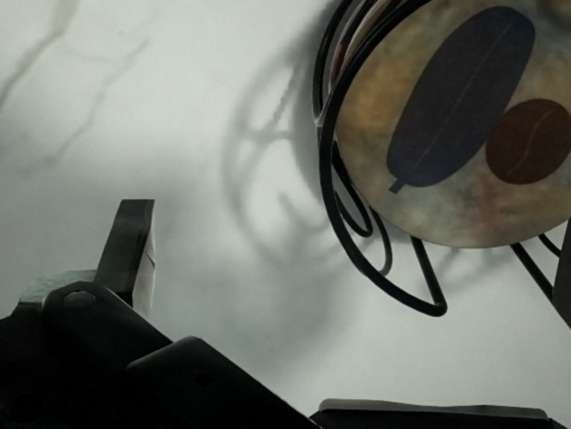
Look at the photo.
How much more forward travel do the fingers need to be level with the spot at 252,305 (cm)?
12.0 cm.

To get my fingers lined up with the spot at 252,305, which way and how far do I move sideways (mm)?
From here, 17 mm to the left.

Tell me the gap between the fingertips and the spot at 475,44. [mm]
About 99 mm from the spot at 475,44.

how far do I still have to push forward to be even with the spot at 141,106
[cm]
Around 12.1 cm forward.

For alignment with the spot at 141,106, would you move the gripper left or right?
I'm going with left.

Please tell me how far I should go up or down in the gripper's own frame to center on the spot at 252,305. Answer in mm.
Move 100 mm down.

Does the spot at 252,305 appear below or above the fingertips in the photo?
In the photo, the spot at 252,305 is below the fingertips.

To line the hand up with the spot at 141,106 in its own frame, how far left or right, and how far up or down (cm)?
Go 6.1 cm to the left and 1.2 cm down.

